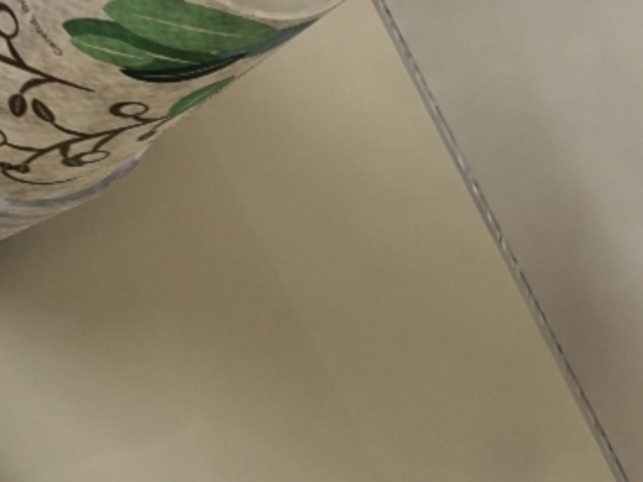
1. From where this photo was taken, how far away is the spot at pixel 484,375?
Around 89.8 cm.
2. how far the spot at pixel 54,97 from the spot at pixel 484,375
20.7 cm
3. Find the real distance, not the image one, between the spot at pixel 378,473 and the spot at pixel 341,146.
Roughly 8.4 cm.
